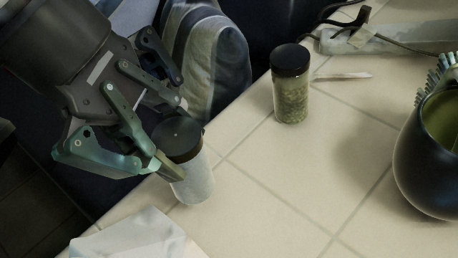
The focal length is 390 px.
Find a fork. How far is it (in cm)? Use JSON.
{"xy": [315, 76], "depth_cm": 50.9}
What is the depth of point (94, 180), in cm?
109.6
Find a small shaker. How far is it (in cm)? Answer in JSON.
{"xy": [190, 193], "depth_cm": 36.9}
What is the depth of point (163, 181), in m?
0.45
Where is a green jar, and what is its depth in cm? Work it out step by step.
Position in the image: (287, 92)
Edges: (273, 98), (309, 96)
Size in the image = √((309 - 273)² + (98 - 96)²) = 36 px
Actual size ≈ 4.1 cm
Depth = focal length × actual size / size in the image = 390 × 4.1 / 36 = 44.4 cm
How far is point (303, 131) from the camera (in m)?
0.47
